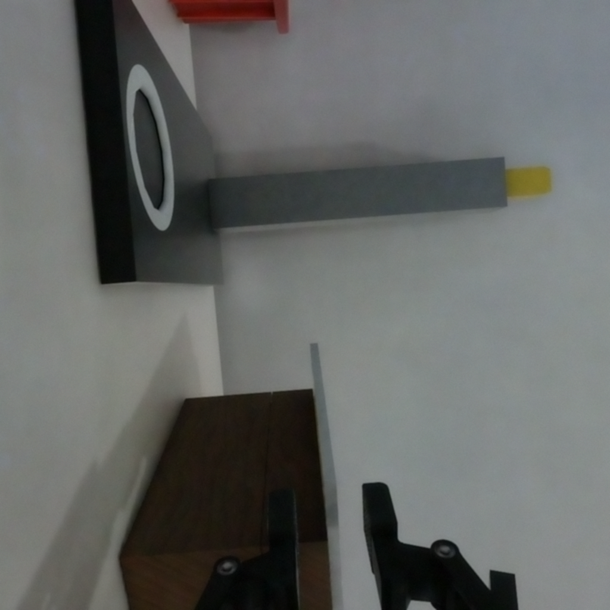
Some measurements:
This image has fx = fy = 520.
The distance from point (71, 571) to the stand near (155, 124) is 6.7 in.
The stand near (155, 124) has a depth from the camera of 8.7 in.
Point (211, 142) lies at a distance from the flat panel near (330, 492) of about 10.7 in.
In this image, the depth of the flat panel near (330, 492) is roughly 6.5 in.
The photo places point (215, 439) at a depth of 9.2 in.
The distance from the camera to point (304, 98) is 15.2 in.
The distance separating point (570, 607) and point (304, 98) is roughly 18.0 in.
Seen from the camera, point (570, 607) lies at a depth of 16.9 in.
